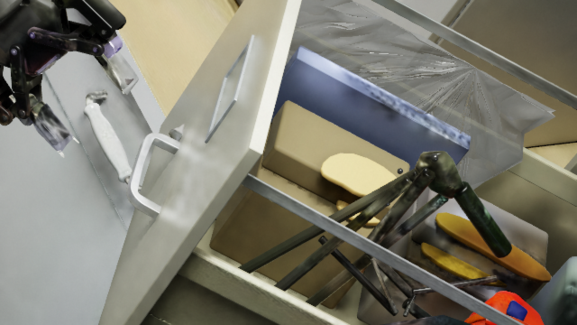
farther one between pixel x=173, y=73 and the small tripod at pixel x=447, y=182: pixel x=173, y=73
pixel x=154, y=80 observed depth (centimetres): 235
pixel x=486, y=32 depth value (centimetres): 231
